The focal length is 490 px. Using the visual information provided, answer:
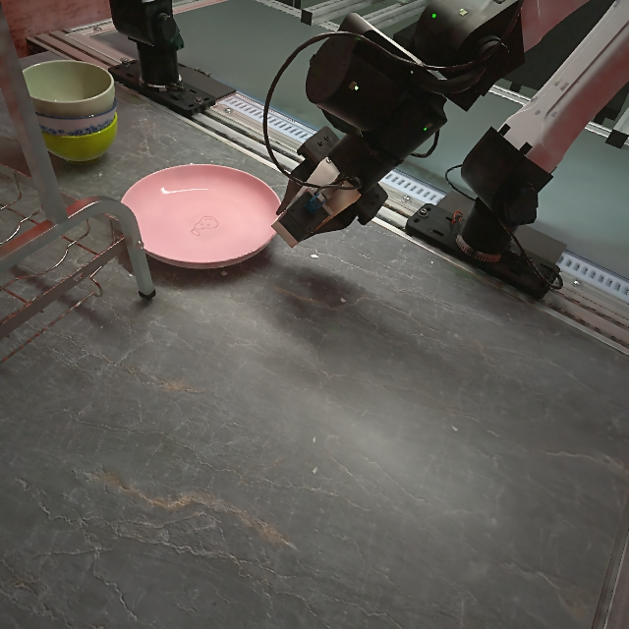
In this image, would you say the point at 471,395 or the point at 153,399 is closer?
the point at 153,399

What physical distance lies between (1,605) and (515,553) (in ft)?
1.264

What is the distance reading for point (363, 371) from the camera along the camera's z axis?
506mm

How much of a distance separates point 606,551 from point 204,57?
1.001m

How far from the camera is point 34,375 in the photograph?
18.06 inches

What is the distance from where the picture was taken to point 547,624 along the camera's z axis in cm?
37.0

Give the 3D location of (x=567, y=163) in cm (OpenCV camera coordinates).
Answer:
(43.5, -26.0, 84.4)

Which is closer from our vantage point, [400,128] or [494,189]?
[400,128]

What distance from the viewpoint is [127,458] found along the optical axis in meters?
0.417

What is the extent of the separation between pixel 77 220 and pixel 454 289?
422mm

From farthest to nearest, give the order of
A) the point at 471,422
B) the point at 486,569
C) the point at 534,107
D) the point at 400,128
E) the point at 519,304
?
the point at 519,304 → the point at 534,107 → the point at 471,422 → the point at 400,128 → the point at 486,569

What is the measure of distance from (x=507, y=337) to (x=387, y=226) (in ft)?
0.725

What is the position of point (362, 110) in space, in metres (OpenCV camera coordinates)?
(0.039, -0.168, 0.405)

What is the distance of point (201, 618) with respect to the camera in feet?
1.137

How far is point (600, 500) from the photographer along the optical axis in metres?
0.442

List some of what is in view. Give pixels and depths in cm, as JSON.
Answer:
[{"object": "silver dish rack", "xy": [129, 239], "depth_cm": 46.3}, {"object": "pale green bowl", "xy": [56, 87], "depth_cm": 66.8}, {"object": "yellow green bowl", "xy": [67, 146], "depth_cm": 63.3}]

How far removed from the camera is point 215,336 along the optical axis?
514 millimetres

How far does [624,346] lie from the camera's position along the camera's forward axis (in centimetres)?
58.5
